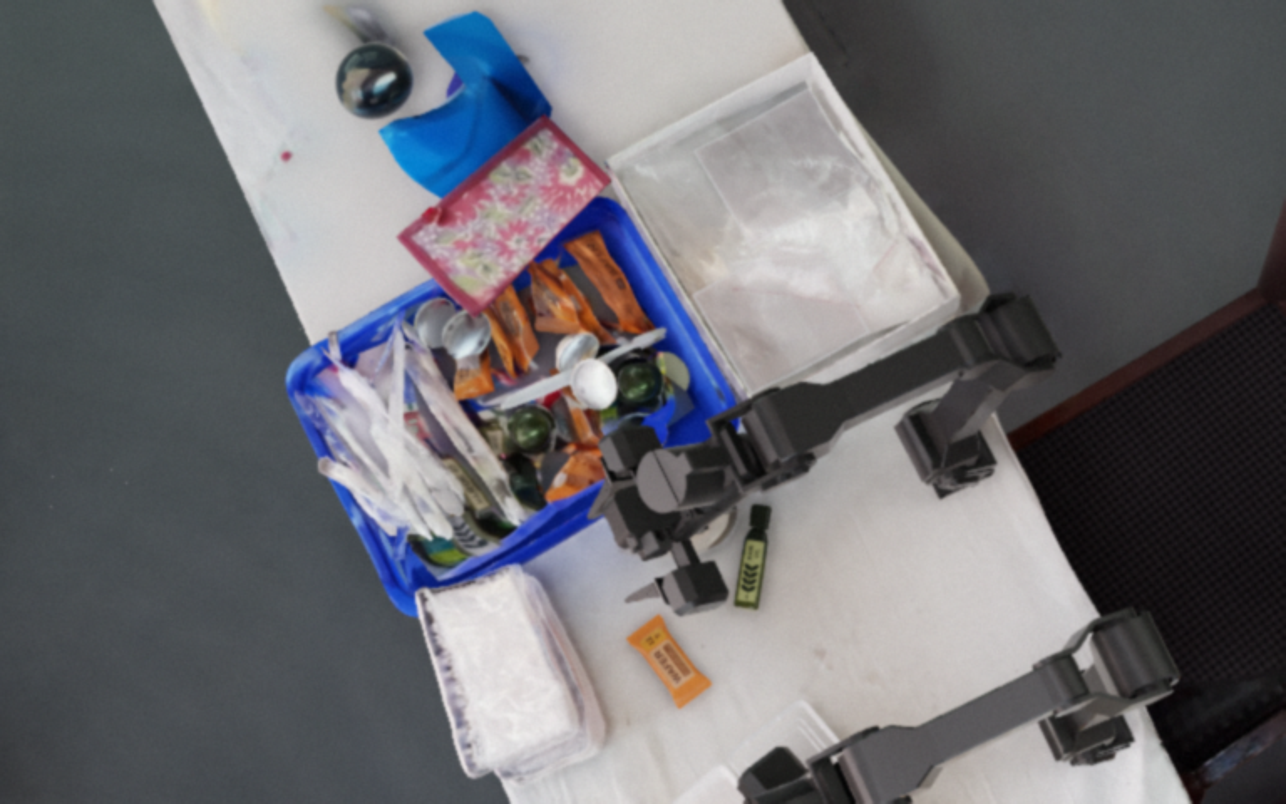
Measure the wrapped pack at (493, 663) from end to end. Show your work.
True size ~ 18.7 cm
Edge pixels: (466, 581), (525, 758)
Size in the image = sqrt((525 - 466)**2 + (758 - 581)**2) = 187 px
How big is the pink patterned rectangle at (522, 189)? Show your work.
True size ~ 21.2 cm
Edge pixels: (433, 279), (572, 140)
Size in the image = sqrt((572 - 433)**2 + (279 - 140)**2) = 197 px
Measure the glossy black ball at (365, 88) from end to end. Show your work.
True size ~ 8.8 cm
Edge pixels: (345, 110), (401, 53)
Size in the image = sqrt((401 - 345)**2 + (110 - 53)**2) = 80 px
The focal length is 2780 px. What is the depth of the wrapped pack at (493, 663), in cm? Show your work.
Distance = focal length * true size / size in the image = 2780 * 18.7 / 187 = 278.0 cm
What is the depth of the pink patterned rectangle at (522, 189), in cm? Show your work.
Distance = focal length * true size / size in the image = 2780 * 21.2 / 197 = 299.2 cm
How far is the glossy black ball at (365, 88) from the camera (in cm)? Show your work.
Distance = focal length * true size / size in the image = 2780 * 8.8 / 80 = 305.8 cm
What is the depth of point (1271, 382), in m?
3.229
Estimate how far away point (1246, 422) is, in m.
3.218
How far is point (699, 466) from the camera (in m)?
2.453
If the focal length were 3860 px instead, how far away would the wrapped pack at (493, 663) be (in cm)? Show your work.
Distance = focal length * true size / size in the image = 3860 * 18.7 / 187 = 386.0 cm
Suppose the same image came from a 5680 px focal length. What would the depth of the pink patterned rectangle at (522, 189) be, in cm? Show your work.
Distance = focal length * true size / size in the image = 5680 * 21.2 / 197 = 611.2 cm
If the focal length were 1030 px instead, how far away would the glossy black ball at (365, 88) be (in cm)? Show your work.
Distance = focal length * true size / size in the image = 1030 * 8.8 / 80 = 113.3 cm
